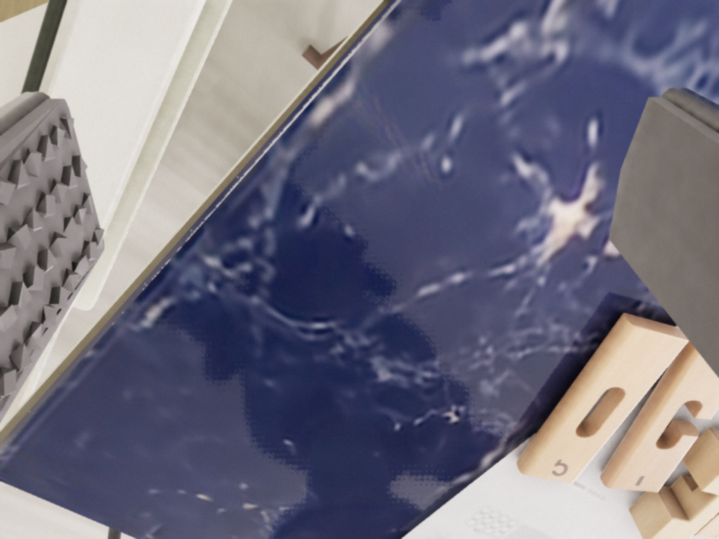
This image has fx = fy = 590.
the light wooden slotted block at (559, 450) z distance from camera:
10.3 inches
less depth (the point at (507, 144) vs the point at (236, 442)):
the point at (507, 144)
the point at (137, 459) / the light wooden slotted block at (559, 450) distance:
7.4 inches
